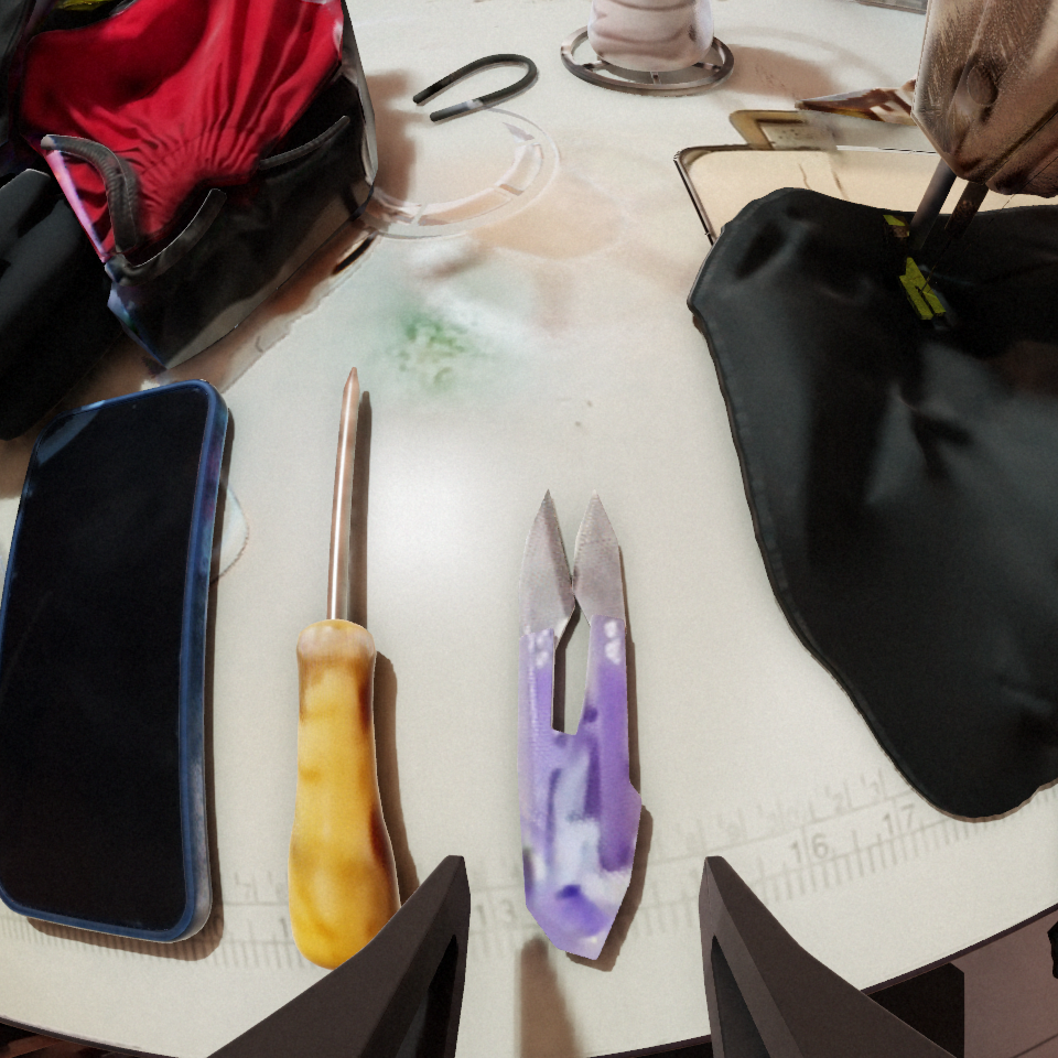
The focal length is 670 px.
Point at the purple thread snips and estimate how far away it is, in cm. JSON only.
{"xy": [590, 812], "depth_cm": 13.8}
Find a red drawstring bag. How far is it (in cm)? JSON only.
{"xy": [196, 129], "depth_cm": 16.3}
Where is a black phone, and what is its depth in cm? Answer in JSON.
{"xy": [127, 844], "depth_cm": 12.9}
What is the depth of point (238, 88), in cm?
16.2
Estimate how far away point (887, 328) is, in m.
0.198
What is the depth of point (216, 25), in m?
0.168
